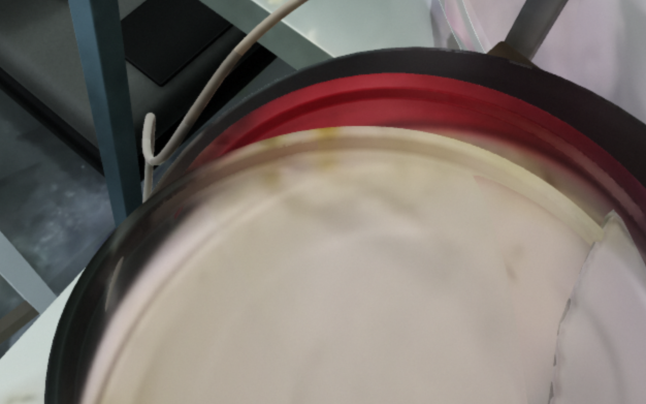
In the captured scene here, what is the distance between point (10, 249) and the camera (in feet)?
3.06

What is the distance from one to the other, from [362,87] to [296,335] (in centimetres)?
12.0

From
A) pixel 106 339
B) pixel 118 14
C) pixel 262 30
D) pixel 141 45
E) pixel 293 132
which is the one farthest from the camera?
pixel 141 45

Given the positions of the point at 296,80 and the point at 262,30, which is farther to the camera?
the point at 296,80

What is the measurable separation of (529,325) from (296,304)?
9.0 cm

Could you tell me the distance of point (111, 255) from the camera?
0.31m

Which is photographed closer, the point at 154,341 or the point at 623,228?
the point at 154,341

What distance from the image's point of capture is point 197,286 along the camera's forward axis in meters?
0.31

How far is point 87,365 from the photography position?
0.951ft

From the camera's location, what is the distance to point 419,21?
571mm

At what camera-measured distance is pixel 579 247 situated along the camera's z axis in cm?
33.1

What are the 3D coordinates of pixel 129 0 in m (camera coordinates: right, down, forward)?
(-0.349, -0.363, 1.418)

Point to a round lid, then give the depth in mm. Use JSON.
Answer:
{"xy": [384, 344], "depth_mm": 305}

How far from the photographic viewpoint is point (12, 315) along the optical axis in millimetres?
1083

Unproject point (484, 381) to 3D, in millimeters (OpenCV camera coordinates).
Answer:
(60, 67, 302)

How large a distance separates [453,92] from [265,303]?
0.425ft

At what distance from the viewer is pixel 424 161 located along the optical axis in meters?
0.35

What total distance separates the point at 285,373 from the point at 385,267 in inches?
2.37
